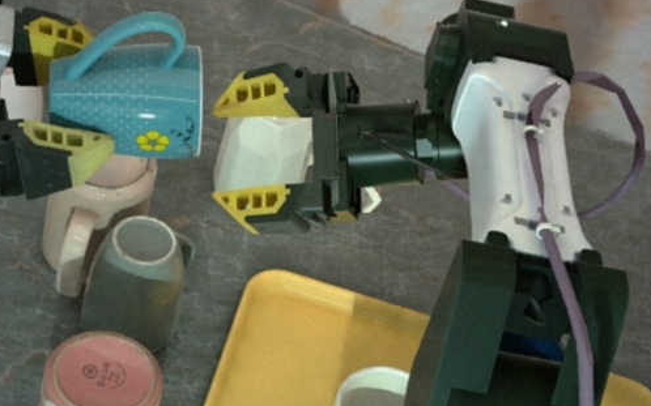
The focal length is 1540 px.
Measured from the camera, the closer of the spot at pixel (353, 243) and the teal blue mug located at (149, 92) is the teal blue mug located at (149, 92).
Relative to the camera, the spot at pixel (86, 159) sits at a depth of 1.03 m.
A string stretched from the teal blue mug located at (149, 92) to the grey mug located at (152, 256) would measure 0.22 m.
